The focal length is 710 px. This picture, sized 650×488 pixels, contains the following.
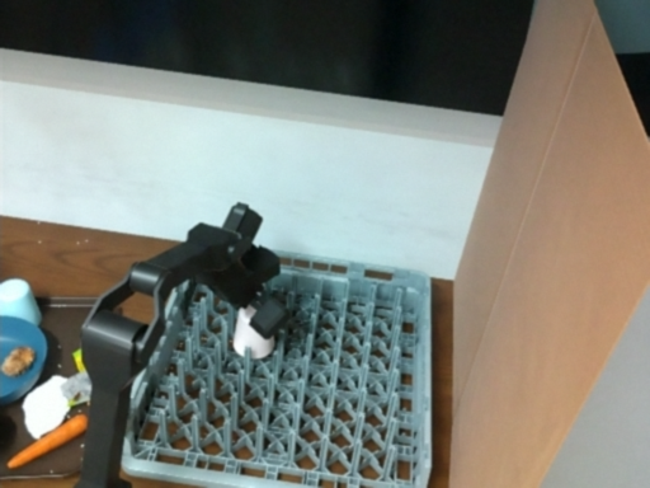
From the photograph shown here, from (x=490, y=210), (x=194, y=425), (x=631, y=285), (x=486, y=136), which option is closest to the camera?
(x=631, y=285)

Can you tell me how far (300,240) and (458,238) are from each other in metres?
0.346

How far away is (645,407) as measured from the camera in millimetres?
1774

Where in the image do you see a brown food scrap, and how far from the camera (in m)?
[17, 360], 1.260 m

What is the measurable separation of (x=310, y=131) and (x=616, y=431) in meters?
1.156

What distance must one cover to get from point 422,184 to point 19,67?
2.764ft

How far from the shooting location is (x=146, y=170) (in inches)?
58.86

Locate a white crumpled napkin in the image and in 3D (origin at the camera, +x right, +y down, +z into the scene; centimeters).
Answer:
(47, 398), at (-47.9, 26.6, 121.8)

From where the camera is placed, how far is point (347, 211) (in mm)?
1500

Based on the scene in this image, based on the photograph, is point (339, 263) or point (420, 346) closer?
point (420, 346)

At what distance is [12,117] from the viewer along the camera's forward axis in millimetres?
1451

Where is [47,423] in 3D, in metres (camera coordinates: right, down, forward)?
(-0.466, 0.302, 1.184)

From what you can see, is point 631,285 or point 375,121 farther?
point 375,121

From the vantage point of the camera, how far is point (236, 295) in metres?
1.154

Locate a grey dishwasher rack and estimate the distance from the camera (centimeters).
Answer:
(311,281), 147.4 centimeters

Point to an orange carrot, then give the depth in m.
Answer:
[76, 427], 1.164 m

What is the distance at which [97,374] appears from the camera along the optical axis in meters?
0.853

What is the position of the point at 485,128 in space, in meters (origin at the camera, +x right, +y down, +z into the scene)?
(0.316, -0.226, 1.389)

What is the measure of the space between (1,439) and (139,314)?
13.72 inches

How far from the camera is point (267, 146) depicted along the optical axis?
142.3 centimetres

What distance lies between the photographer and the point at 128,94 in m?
1.387
